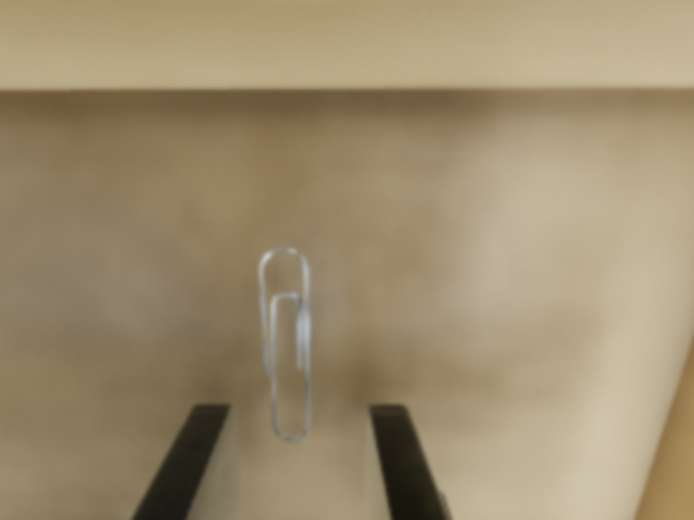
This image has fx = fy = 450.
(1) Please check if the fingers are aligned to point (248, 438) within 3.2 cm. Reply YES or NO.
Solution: YES
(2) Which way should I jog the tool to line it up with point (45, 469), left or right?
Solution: left
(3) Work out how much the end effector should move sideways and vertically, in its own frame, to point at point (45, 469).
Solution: left 2.5 in and down 0.9 in
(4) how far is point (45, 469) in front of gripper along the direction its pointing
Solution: 1.0 in
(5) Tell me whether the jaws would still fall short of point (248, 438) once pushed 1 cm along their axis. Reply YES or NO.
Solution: YES
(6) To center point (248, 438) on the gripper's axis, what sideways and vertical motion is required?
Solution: left 0.5 in and down 0.5 in
